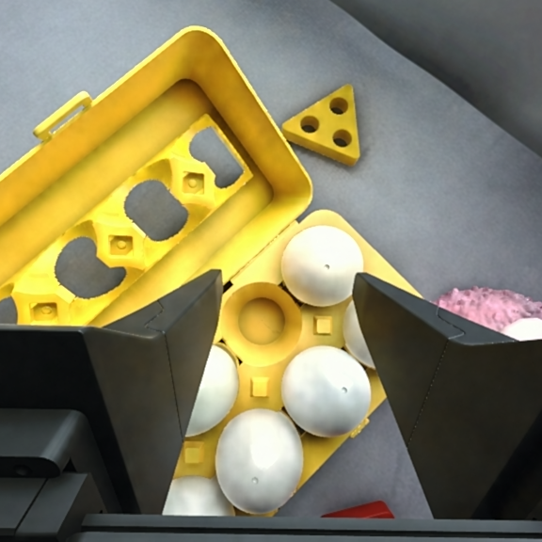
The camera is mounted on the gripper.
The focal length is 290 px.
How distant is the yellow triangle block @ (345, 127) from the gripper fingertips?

About 123 millimetres.

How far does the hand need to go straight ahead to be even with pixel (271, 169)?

Still 77 millimetres.

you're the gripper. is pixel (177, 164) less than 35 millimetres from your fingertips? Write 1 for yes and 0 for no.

0

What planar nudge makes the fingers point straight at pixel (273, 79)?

You'd go 4 millimetres left and 82 millimetres up.

